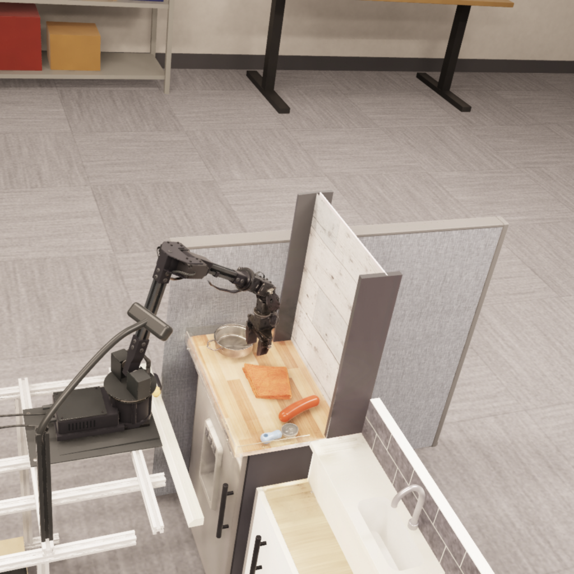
[INFO] lens-to-white cabinet panel near <268, 540> distance: 1.68 meters
[INFO] far object the red hot dog near <284, 413> vs the point at <440, 459>: The point at <440, 459>
[INFO] sensor-to-orange folded cloth near <273, 379> distance: 1.84 meters
[INFO] the silver metal pot near <228, 346> camera depth: 1.93 meters
